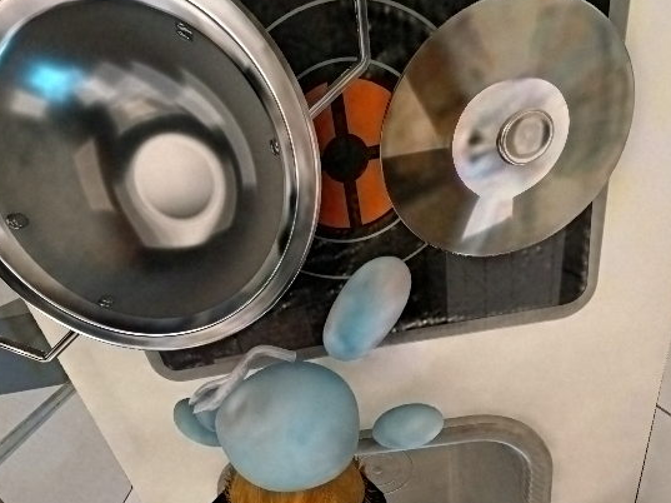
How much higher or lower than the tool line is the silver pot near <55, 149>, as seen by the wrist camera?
up 10.9 cm

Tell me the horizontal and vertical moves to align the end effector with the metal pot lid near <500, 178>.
right 6.9 cm, up 10.0 cm

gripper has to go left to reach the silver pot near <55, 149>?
yes

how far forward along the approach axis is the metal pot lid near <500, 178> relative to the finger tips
~3.8 cm

